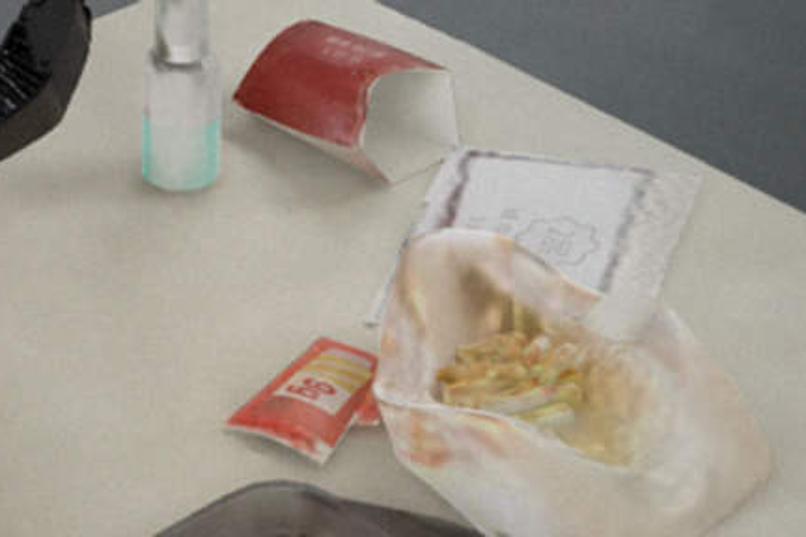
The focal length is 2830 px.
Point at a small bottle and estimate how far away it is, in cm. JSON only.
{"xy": [170, 155], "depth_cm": 139.0}
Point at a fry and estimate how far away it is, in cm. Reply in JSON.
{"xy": [540, 364], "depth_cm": 121.7}
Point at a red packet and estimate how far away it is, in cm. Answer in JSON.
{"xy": [316, 401], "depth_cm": 123.4}
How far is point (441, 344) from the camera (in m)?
1.231
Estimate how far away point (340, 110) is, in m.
1.404
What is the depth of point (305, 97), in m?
1.429
